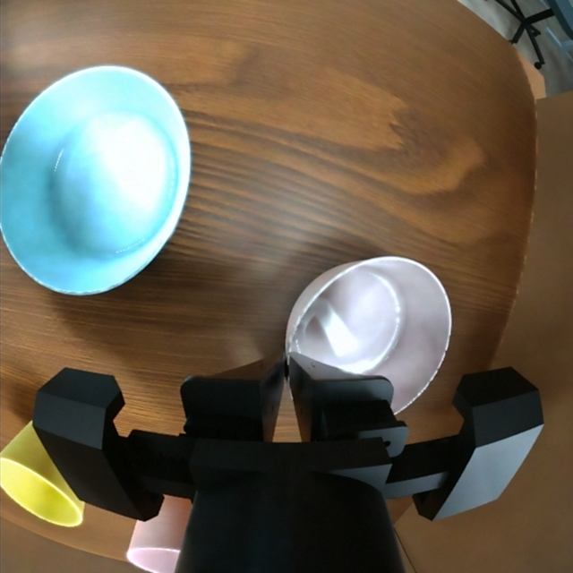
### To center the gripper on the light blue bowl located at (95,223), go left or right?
left

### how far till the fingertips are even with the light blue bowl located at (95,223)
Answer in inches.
0.3

